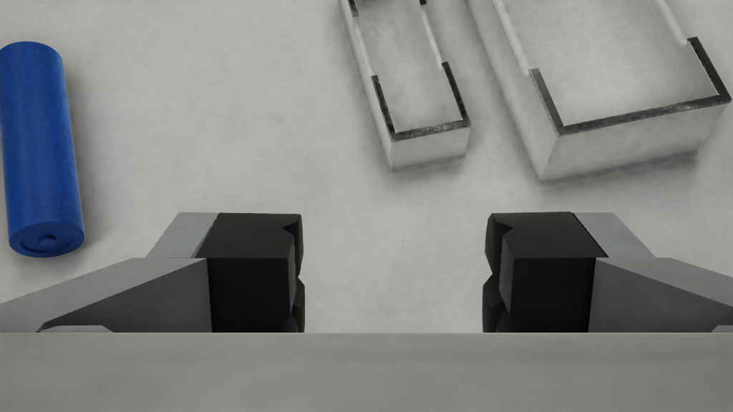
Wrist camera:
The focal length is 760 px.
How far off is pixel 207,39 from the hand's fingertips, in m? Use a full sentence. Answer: The gap between the jaw tips and pixel 207,39 is about 0.116 m.
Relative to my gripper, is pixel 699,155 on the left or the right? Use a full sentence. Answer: To line up with pixel 699,155, the gripper must shift right.
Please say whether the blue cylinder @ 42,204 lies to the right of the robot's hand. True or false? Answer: false
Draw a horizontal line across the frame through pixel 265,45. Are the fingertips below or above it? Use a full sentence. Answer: The fingertips appear below pixel 265,45 in the frame.
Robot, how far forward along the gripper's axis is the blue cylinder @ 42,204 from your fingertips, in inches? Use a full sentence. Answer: Moving straight along its axis, the tool tip reaches the level of the blue cylinder @ 42,204 after 2.2 in.
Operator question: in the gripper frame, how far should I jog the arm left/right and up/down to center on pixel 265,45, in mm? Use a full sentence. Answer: To line the gripper up with pixel 265,45 in its own frame, it should move 29 mm to the left and 15 mm up.
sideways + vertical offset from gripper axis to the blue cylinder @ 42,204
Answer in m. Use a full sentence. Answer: The alignment correction needed for the blue cylinder @ 42,204 in the end effector's frame is 0.069 m to the left and 0.011 m down.
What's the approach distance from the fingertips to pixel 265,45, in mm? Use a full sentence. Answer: Counting only the direction the gripper points, pixel 265,45 is ahead of the jaw tips by 105 mm.
